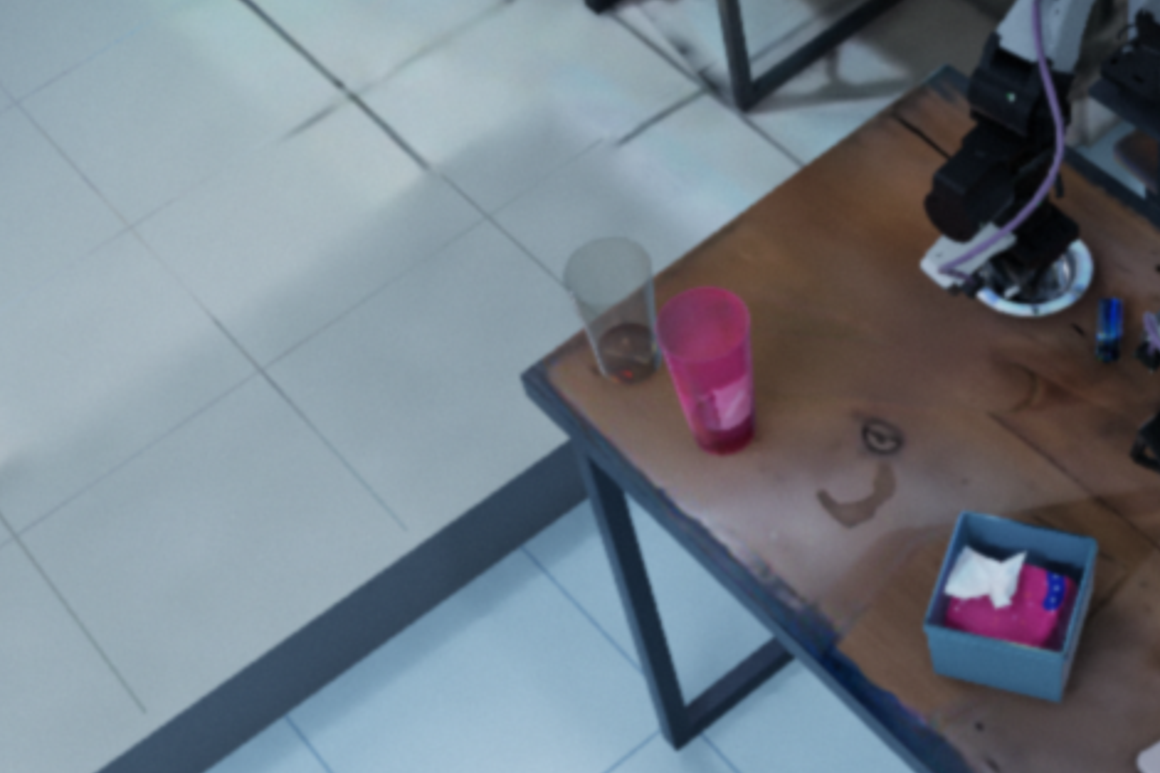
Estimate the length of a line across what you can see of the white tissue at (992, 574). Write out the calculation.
Physical span ~ 5.2 cm
Opposite edges: (955, 565), (1016, 580)
Span in the image = sqrt((1016 - 955)**2 + (580 - 565)**2) = 63 px
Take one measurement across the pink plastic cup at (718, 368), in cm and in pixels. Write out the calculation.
Physical span ~ 7.6 cm
Opposite edges: (673, 384), (752, 358)
Span in the image = sqrt((752 - 673)**2 + (384 - 358)**2) = 83 px
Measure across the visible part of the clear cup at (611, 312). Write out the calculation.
Physical span ~ 14.9 cm
Opposite edges: (602, 237), (621, 384)
Span in the image = sqrt((621 - 602)**2 + (384 - 237)**2) = 148 px
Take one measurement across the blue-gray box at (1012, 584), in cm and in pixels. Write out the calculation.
Physical span ~ 14.2 cm
Opposite edges: (988, 686), (1028, 523)
Span in the image = sqrt((1028 - 988)**2 + (686 - 523)**2) = 168 px
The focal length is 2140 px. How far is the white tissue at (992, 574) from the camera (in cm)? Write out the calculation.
Depth = focal length * physical span / span in the image = 2140 * 5.2 / 63 = 176.6 cm
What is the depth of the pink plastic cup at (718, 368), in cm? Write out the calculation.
Depth = focal length * physical span / span in the image = 2140 * 7.6 / 83 = 196.0 cm
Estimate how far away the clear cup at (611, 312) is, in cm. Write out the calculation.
Depth = focal length * physical span / span in the image = 2140 * 14.9 / 148 = 215.4 cm
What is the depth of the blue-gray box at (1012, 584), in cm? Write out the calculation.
Depth = focal length * physical span / span in the image = 2140 * 14.2 / 168 = 180.9 cm
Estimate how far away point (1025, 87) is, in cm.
184.1
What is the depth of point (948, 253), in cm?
198.7
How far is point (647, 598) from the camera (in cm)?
240.0
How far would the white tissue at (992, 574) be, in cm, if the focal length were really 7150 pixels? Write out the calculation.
Depth = focal length * physical span / span in the image = 7150 * 5.2 / 63 = 590.2 cm
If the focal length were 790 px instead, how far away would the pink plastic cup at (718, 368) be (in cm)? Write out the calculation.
Depth = focal length * physical span / span in the image = 790 * 7.6 / 83 = 72.3 cm
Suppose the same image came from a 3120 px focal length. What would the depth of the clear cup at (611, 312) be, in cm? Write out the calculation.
Depth = focal length * physical span / span in the image = 3120 * 14.9 / 148 = 314.1 cm
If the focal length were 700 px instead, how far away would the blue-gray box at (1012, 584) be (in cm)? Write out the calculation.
Depth = focal length * physical span / span in the image = 700 * 14.2 / 168 = 59.2 cm
